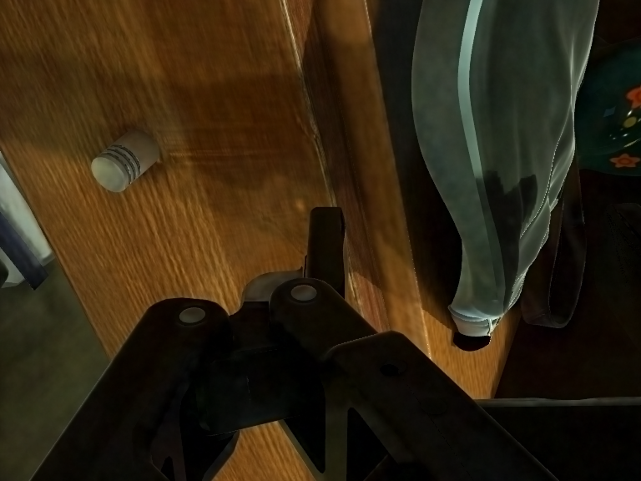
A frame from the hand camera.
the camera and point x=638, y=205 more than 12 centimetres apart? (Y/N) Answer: Y
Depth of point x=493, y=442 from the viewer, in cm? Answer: About 8.3 centimetres from the camera.
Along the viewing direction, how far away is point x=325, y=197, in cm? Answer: Around 19.6 centimetres.
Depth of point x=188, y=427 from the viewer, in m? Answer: It's about 0.121 metres away.
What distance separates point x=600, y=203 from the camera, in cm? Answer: Approximately 43.2 centimetres.
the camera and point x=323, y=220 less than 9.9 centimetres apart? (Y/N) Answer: N
